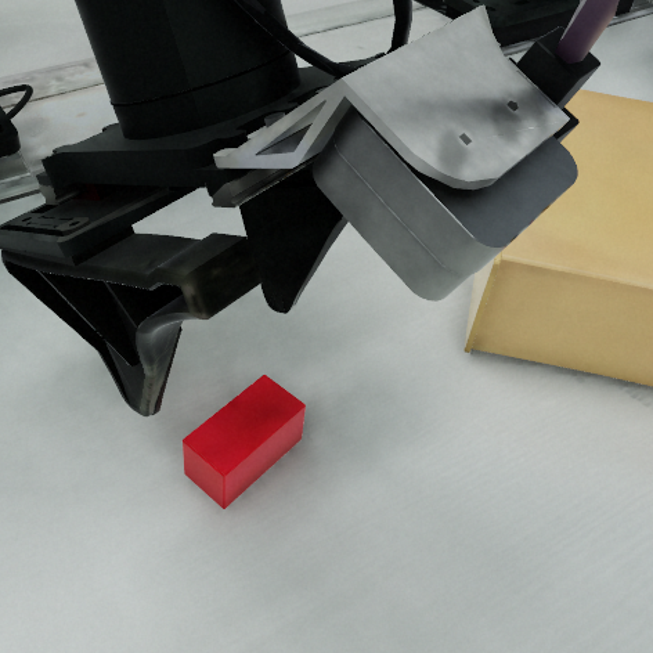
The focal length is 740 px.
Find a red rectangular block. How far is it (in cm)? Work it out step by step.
Location: (259, 411)
Edge pixels: (194, 482), (291, 394)
Size in pixels = √((291 − 194)² + (482 − 394)²) = 131 px
Physical size ≈ 5.6 cm
Depth = focal length × physical size / size in pixels = 740 × 5.6 / 131 = 31.6 cm
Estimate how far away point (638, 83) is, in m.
0.605
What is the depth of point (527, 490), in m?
0.322
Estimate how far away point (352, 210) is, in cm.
15.8
